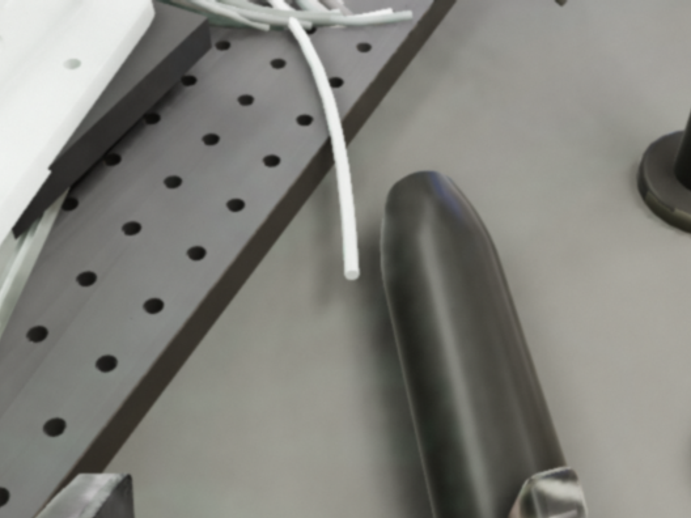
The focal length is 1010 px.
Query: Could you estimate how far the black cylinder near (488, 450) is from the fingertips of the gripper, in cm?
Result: approximately 11.4 cm
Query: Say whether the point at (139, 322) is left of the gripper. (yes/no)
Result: yes
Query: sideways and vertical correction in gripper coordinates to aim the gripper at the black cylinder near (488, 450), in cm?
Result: 1.6 cm to the right and 3.0 cm down
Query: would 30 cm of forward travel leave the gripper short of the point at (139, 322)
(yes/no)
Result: no
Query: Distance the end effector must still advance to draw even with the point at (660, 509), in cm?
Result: approximately 13.9 cm
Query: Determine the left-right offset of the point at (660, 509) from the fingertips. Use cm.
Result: 7.0 cm to the right
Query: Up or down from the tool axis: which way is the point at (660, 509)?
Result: down
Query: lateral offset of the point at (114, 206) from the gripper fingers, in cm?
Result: 10.6 cm to the left
